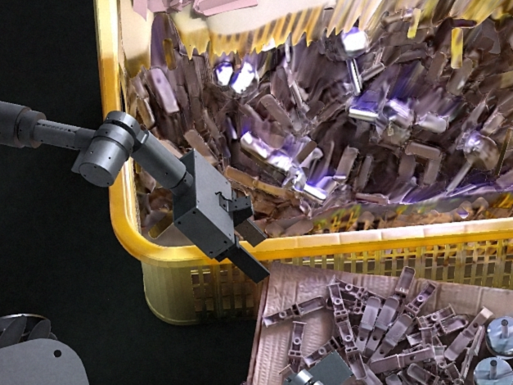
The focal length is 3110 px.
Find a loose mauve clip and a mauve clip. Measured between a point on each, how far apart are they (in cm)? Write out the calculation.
Loose mauve clip: at (271, 319), depth ≈ 473.8 cm
Mauve clip: at (355, 367), depth ≈ 467.9 cm
Gap across the image ≈ 14.1 cm
Depth gap = 473.8 - 467.9 = 5.9 cm
Distance = sqrt(gap across the image^2 + depth gap^2) = sqrt(14.1^2 + 5.9^2) = 15.3 cm
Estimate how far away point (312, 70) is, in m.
4.960
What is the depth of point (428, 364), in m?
4.669
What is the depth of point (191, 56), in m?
4.897
